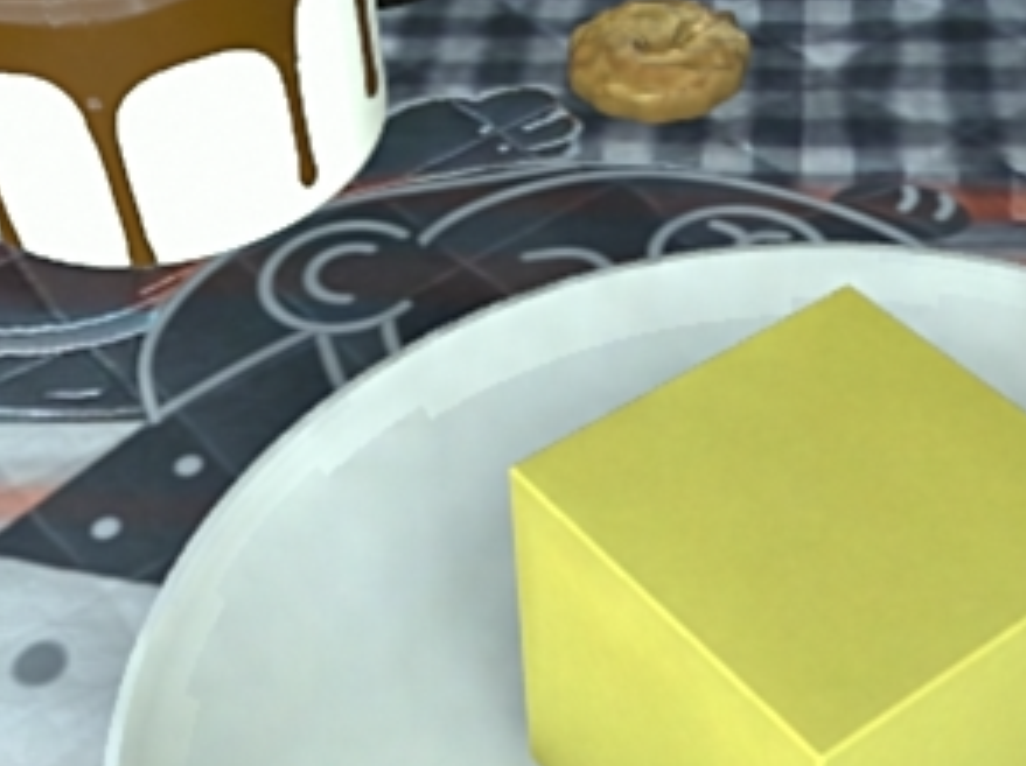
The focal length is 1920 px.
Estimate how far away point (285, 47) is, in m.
0.231
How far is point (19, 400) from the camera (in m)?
0.359
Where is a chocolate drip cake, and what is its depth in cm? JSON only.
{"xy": [155, 78], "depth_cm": 22.5}
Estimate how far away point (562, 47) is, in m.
0.430
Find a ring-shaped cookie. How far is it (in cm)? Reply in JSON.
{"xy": [695, 68], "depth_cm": 40.5}
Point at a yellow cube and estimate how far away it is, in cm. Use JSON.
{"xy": [943, 603], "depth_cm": 22.3}
